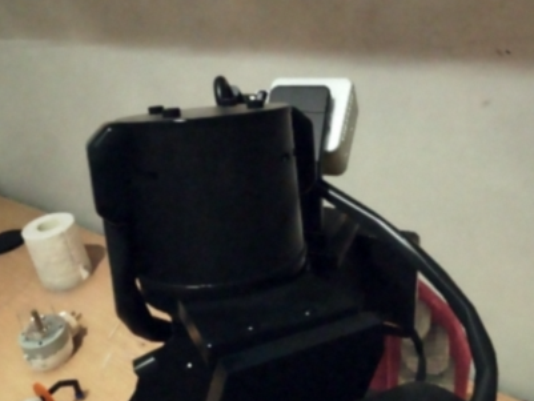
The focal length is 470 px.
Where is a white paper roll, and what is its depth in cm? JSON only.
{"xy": [64, 268], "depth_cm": 73.6}
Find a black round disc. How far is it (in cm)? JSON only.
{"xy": [4, 237], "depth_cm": 90.1}
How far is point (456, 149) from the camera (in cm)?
44.6
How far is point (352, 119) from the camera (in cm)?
21.5
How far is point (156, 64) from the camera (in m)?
0.633
